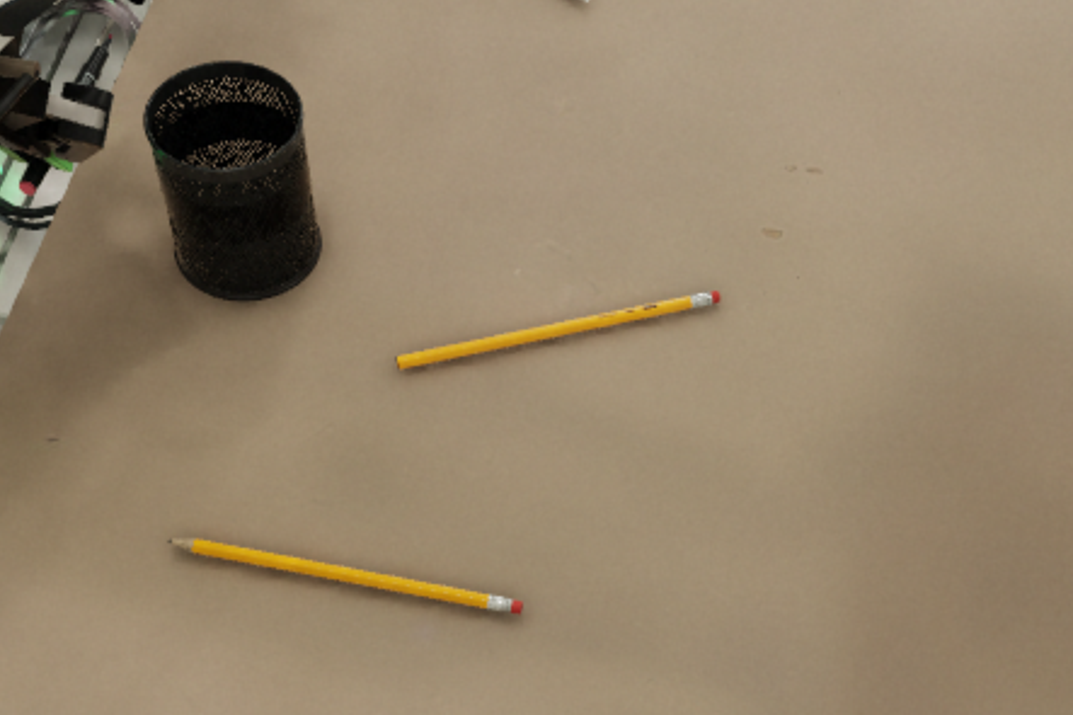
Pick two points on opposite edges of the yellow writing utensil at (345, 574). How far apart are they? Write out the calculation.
Real size ≈ 18.3 cm
Edges: (167, 540), (523, 608)
Size in the image = √((523 - 167)² + (608 - 540)²) = 362 px
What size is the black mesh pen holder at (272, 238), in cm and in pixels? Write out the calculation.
Real size ≈ 12.7 cm
Edges: (210, 63), (266, 299)
Size in the image = √((266 - 210)² + (299 - 63)²) = 243 px
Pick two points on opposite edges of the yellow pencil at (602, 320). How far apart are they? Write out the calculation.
Real size ≈ 18.5 cm
Edges: (397, 363), (719, 296)
Size in the image = √((719 - 397)² + (363 - 296)²) = 329 px
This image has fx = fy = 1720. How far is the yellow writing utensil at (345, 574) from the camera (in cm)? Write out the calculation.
Distance = focal length × real size / size in the image = 1720 × 18.3 / 362 = 87.0 cm
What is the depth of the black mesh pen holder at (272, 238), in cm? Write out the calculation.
Distance = focal length × real size / size in the image = 1720 × 12.7 / 243 = 89.9 cm
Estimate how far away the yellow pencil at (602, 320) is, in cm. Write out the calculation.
Distance = focal length × real size / size in the image = 1720 × 18.5 / 329 = 96.7 cm
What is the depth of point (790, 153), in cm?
104.2
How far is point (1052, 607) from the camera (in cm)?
88.2
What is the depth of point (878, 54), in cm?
109.3
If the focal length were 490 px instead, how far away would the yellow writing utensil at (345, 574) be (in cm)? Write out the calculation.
Distance = focal length × real size / size in the image = 490 × 18.3 / 362 = 24.8 cm
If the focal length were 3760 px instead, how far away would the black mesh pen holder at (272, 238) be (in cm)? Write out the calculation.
Distance = focal length × real size / size in the image = 3760 × 12.7 / 243 = 196.5 cm
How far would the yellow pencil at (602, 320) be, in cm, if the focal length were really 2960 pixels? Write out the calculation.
Distance = focal length × real size / size in the image = 2960 × 18.5 / 329 = 166.4 cm
